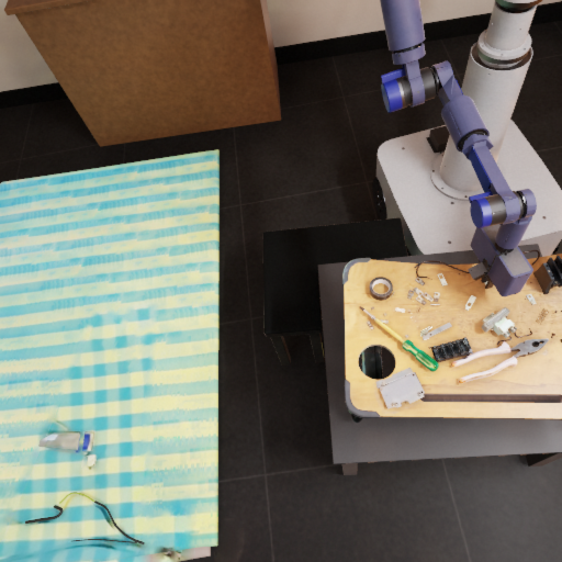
Please identify which of the spot at column 420, row 537 and the grey metal cover plate located at column 396, row 392 is nearest the camera. Use a full sentence.
Answer:
Comparing the spot at column 420, row 537 with the grey metal cover plate located at column 396, row 392, the nearer to the camera is the grey metal cover plate located at column 396, row 392.
Please identify which of the pliers located at column 530, row 348 and the spot at column 13, row 499 is nearest the camera. Use a full sentence.
Answer:
Comparing the pliers located at column 530, row 348 with the spot at column 13, row 499, the nearer to the camera is the pliers located at column 530, row 348.
Is the separation between the black ribbed block located at column 439, row 350 and the camera under 0.56 meters? Write 1 for yes and 0 for no.
Answer:
0
Tell me how far into the scene the green screwdriver located at column 420, row 358 sits, measured from the camera. Use a full sentence.
Answer:
From the lens, the green screwdriver located at column 420, row 358 is about 1.02 meters away.
